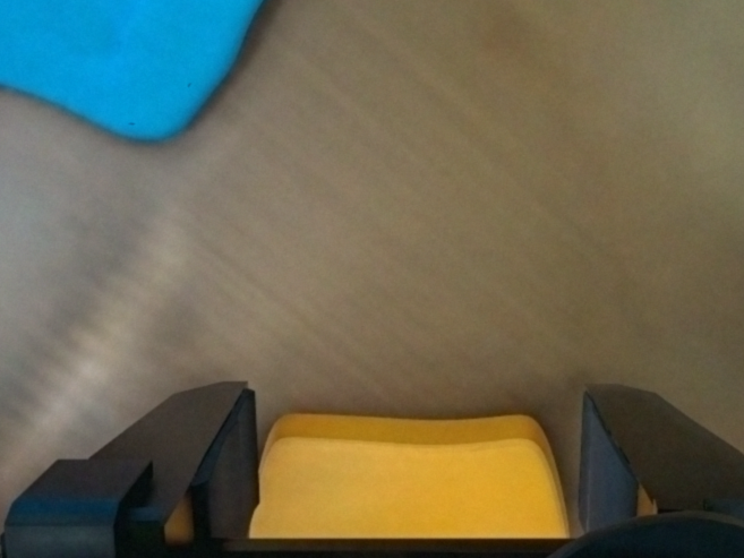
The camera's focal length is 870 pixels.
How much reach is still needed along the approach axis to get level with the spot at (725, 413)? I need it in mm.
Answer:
~10 millimeters
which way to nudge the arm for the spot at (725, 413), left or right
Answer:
right
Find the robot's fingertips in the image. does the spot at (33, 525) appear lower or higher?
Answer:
lower
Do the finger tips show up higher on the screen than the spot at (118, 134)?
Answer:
no
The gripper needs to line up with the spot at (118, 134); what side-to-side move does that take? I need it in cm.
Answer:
left by 4.8 centimeters
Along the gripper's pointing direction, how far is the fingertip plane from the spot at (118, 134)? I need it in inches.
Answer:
~0.4 inches
